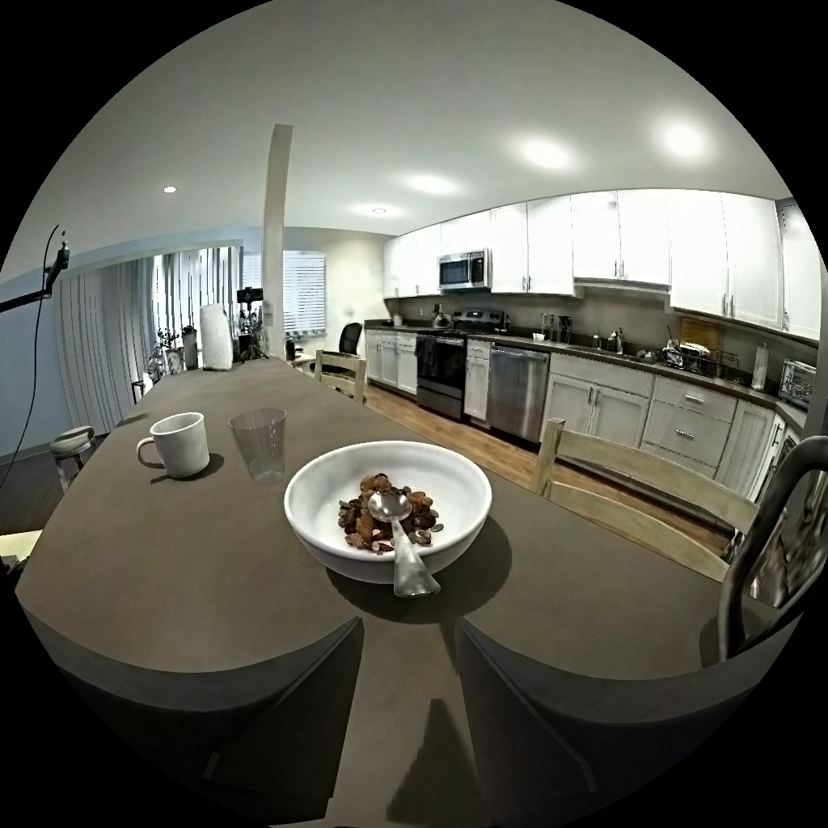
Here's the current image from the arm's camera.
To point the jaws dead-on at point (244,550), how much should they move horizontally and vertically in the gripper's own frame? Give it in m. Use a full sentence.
The sideways and vertical offset from the gripper's axis to point (244,550) is 0.16 m to the left and 0.09 m down.
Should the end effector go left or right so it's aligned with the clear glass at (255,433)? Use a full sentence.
In the photo, the clear glass at (255,433) is found to the left of the gripper.
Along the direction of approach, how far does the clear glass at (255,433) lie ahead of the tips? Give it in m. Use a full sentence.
Along the gripper's pointing direction, the clear glass at (255,433) lies ahead of the fingertips by 0.22 m.
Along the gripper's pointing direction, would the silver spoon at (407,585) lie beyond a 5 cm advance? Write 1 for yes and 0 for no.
0
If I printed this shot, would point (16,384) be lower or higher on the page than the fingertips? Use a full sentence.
Point (16,384) is higher in the shot.
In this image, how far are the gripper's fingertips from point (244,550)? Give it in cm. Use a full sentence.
The gap from the gripper tips to point (244,550) is around 22 cm.
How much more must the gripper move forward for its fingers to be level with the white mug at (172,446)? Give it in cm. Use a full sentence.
Looking down the gripper's axis, the fingertips are behind the white mug at (172,446) by 22 cm.
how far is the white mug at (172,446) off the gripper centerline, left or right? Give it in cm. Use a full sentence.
The sideways correction needed to align the end effector with the white mug at (172,446) is 32 cm to the left.
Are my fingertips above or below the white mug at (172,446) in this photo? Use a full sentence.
In the photo, the fingertips are below the white mug at (172,446).
